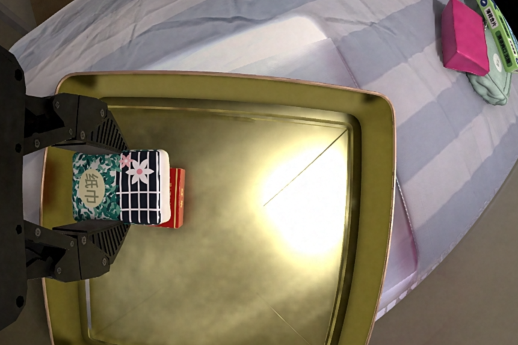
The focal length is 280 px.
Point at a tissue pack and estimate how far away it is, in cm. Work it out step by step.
Location: (95, 190)
Edge pixels: (119, 153), (121, 220)
Size in pixels = √((121 - 119)² + (220 - 153)²) = 67 px
Real size ≈ 4.6 cm
Depth = focal length × real size / size in pixels = 280 × 4.6 / 67 = 19.2 cm
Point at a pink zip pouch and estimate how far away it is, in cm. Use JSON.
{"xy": [455, 48], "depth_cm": 23.0}
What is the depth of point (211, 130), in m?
0.272
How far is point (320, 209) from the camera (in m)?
0.258
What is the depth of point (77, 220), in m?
0.183
